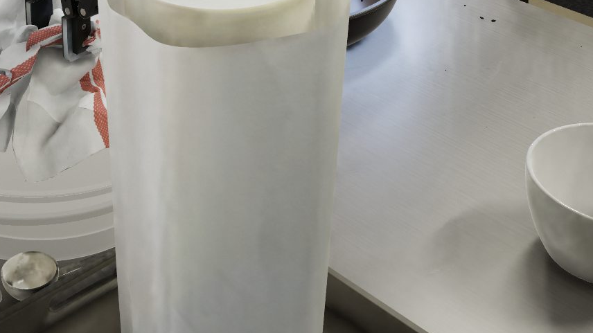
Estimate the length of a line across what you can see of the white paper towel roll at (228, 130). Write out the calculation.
Real span ≈ 13.2 cm
Endpoints: (108, 130), (339, 130)
Span in the image = 339 - 108 = 231 px
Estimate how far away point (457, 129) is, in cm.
92.0
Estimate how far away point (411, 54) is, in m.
1.036
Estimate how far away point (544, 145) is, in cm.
77.7
